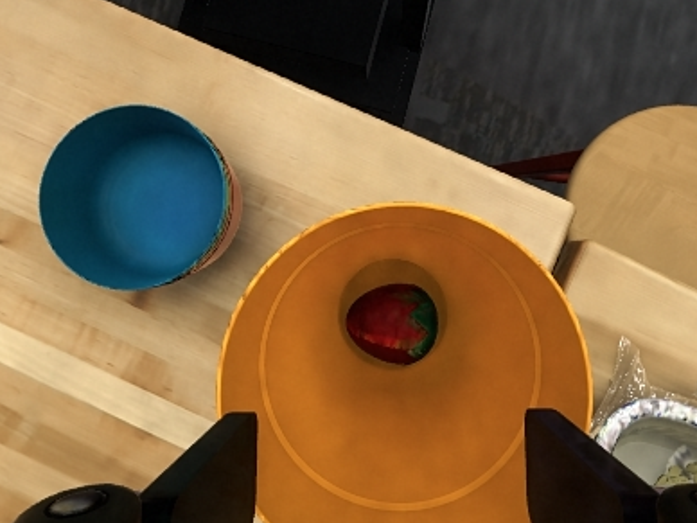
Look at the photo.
(1) Say whether the point at (51,227) sits closer to the lens than the point at (176,324) does.
Solution: Yes
(2) From where this photo was taken, how far away is the blue plastic bowl seen at (108,173)? Use a full sentence.
Solution: The blue plastic bowl seen at (108,173) lies at roughly 338mm from the camera.
(3) How far away from the viewer does the point at (555,218) sit? Use a full sentence.
Solution: Relative to the camera, the point at (555,218) sits at a depth of 336mm.
(4) I want to know how far the point at (6,408) is from the camera. Tell me briefly.
Solution: The point at (6,408) appears at a camera distance of 374mm.
(5) Would you say the point at (189,414) sits under 850mm away from the camera?
Solution: Yes
(6) Depth to the point at (667,220), please. Use a full sentence.
Solution: In camera coordinates, the point at (667,220) has a depth of 548mm.
(7) How far from the point at (667,220) is the blue plastic bowl seen at (108,173)? Use a full sentence.
Solution: The direct distance between the blue plastic bowl seen at (108,173) and the point at (667,220) works out to 622mm.
(8) how far away is the point at (329,18) from the camera in this shot
Tell me briefly.
Solution: The point at (329,18) appears at a camera distance of 1115mm.
